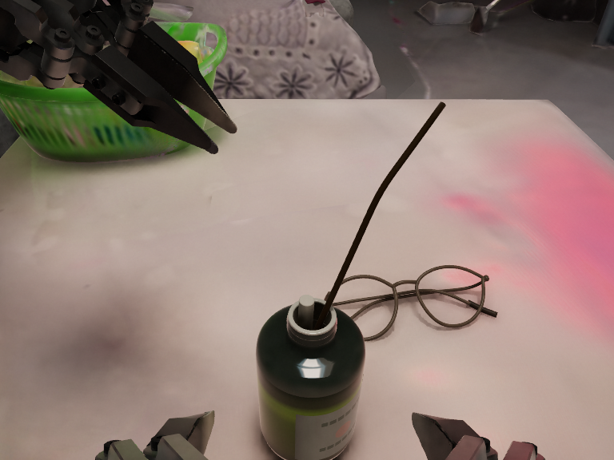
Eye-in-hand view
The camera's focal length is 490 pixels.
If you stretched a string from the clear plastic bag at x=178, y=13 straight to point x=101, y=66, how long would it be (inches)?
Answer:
18 in
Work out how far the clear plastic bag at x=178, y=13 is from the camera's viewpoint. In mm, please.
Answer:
600 mm
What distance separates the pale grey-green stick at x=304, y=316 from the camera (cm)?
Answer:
25 cm
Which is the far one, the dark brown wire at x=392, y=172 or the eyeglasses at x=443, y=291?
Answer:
the eyeglasses
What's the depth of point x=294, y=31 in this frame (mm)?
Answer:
1172 mm
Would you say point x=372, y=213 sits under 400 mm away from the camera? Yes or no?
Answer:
yes
